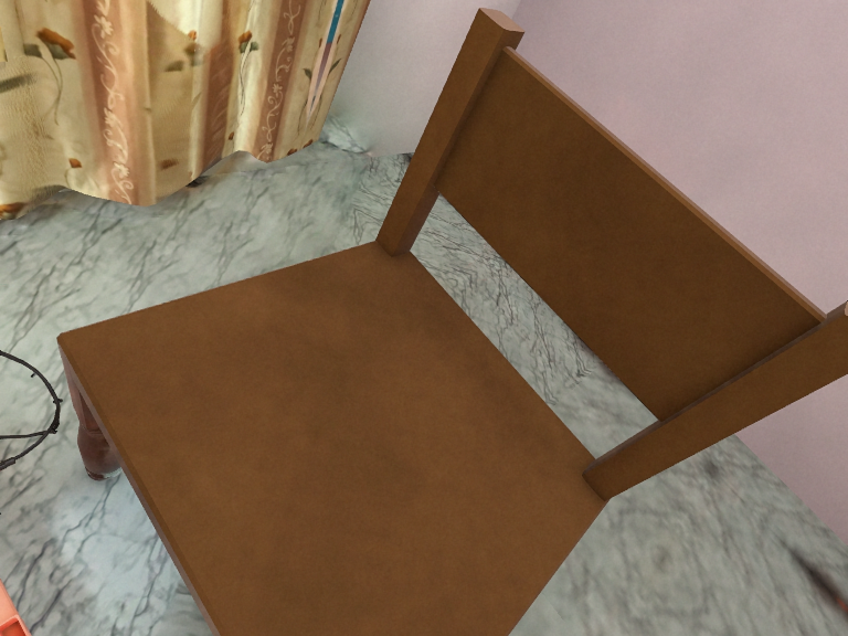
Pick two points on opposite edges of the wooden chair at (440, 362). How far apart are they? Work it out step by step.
True size ≈ 67.4 cm
Opposite edges: (176, 568), (672, 184)
Size in the image = √((672 - 176)² + (568 - 184)²) = 627 px
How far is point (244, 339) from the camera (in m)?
0.664
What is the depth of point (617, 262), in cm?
61.6
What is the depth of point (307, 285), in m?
0.768
